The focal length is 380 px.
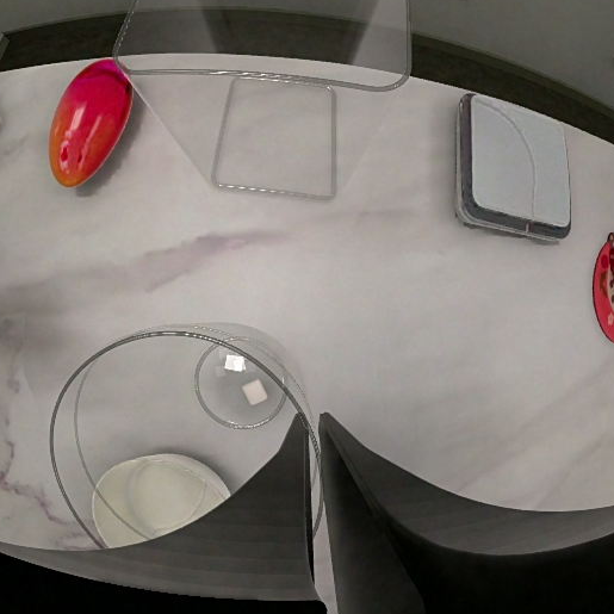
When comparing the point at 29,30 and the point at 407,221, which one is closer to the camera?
the point at 407,221

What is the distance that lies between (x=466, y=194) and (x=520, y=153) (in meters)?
0.07

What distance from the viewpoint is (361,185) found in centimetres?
28.8

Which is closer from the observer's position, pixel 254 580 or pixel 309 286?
pixel 254 580

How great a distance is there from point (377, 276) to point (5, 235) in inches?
13.40

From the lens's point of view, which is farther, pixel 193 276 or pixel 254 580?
pixel 193 276

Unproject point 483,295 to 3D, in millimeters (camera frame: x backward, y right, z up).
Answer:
(-293, 147, 9)

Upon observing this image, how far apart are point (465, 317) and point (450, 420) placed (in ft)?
0.28

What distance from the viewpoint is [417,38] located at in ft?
3.27

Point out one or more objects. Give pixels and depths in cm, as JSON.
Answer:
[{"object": "clear square container", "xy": [301, 101], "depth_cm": 13.2}]

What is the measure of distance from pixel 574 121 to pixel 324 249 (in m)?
1.41

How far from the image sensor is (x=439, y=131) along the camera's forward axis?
292 mm

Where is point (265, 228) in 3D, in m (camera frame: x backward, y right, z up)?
(-0.285, -0.032, 0.060)

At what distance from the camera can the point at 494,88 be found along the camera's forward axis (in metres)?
1.04

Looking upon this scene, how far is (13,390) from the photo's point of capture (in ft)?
0.90

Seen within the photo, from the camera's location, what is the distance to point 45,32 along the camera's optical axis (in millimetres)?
962

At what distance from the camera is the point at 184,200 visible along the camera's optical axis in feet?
0.93

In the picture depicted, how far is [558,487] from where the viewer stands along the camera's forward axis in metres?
0.30
